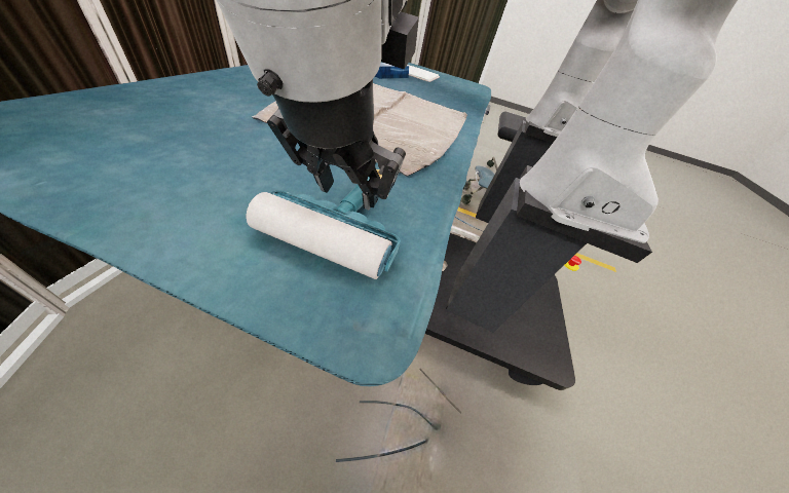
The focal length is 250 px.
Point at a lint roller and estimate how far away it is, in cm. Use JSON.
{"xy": [302, 221], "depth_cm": 26.4}
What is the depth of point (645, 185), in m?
0.37
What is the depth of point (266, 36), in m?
0.12
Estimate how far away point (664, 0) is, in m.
0.30
